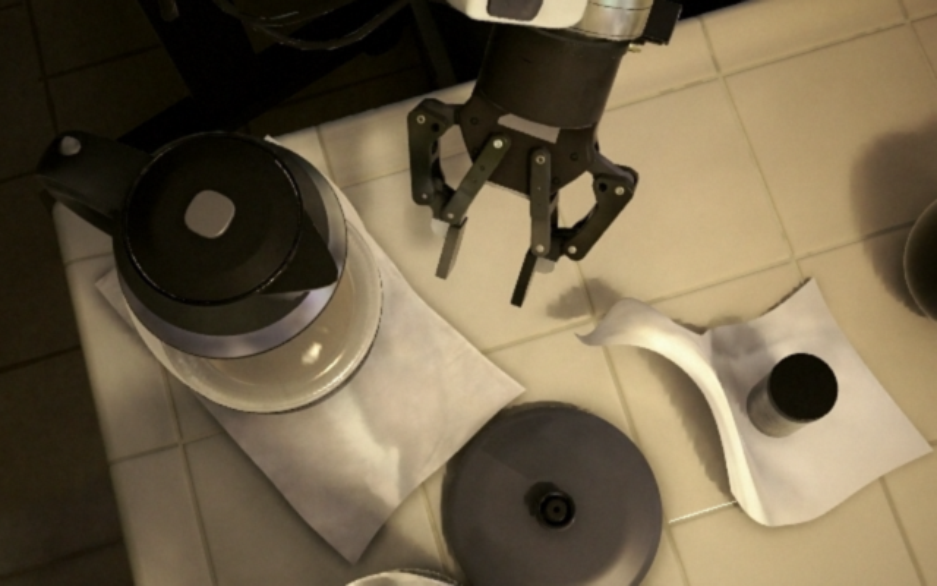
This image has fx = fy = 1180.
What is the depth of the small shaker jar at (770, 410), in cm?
84.6
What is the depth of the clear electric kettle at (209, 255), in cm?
67.8
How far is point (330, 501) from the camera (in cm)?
81.1
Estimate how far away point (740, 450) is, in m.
0.79
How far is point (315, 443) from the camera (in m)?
0.83
